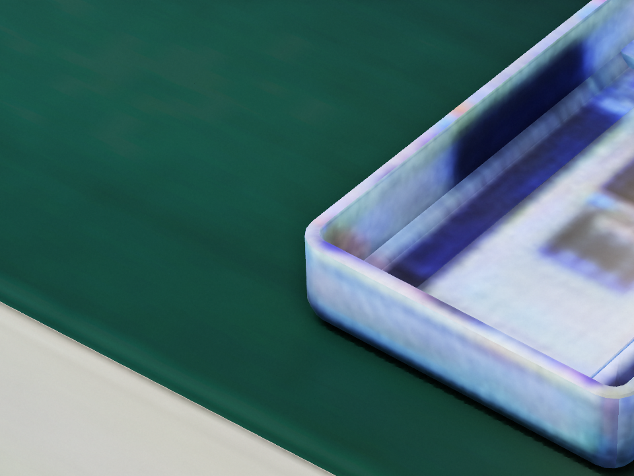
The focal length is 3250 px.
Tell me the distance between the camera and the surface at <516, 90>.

0.613m

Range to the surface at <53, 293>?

0.596m

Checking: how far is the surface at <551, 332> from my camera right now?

0.579m

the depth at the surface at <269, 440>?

0.565m

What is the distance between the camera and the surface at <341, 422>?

0.568m

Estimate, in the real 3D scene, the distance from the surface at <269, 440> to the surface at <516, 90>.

0.092m

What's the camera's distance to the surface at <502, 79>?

0.610m

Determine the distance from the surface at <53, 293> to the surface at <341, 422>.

0.064m

